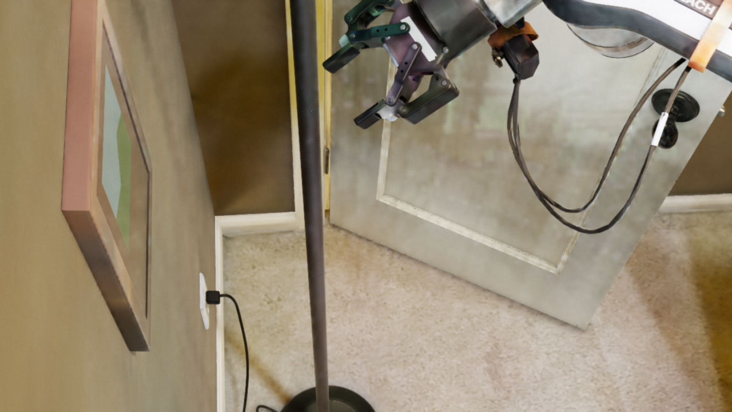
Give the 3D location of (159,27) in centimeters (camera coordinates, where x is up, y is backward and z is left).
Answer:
(24.5, -155.0, 28.4)

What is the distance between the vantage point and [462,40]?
109.1 cm

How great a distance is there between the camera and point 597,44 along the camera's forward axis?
103.7 centimetres

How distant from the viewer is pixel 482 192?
210.5 cm

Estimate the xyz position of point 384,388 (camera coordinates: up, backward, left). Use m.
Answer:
(-0.378, -2.339, -0.038)

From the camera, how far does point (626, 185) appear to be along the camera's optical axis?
1848 mm

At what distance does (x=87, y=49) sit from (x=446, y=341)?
1586 millimetres

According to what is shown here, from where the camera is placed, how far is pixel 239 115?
80.65 inches

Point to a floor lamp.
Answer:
[310,177]

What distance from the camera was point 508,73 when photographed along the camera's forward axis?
68.76 inches

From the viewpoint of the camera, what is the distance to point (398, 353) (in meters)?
2.373

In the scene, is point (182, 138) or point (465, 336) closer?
point (182, 138)

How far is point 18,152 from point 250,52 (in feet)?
3.816

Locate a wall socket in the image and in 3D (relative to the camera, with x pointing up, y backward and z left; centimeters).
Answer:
(203, 308), at (-17.9, -197.2, 28.3)

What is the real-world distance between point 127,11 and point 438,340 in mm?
1309

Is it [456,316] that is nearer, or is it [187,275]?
[187,275]

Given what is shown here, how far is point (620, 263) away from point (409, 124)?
1.547ft

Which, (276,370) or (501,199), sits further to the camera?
(276,370)

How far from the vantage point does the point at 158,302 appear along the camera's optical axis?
4.597 ft
